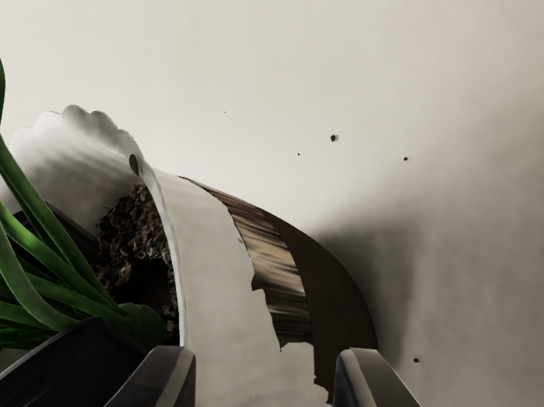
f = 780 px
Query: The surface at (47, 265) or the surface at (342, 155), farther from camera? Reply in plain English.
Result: I'd go with the surface at (342, 155).
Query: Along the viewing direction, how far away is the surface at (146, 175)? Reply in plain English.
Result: About 6.2 inches from the camera.
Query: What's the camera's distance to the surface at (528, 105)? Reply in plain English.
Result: Roughly 7.6 inches from the viewpoint.
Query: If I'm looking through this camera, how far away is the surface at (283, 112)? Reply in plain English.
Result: Maybe 10.2 inches.
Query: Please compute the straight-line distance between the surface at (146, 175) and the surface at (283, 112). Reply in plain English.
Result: Close to 4.3 inches.
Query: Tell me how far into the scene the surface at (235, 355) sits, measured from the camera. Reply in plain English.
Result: The camera is 6.2 inches from the surface at (235, 355).
